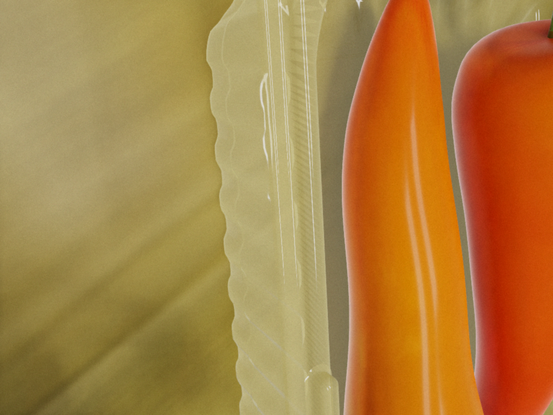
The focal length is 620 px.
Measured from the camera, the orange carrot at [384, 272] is 142 mm away.
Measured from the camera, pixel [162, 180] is 137 mm away.
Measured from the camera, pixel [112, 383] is 141 mm away.
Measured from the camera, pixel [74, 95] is 123 mm away.
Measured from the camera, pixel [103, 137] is 128 mm away.
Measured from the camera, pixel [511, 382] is 177 mm away.
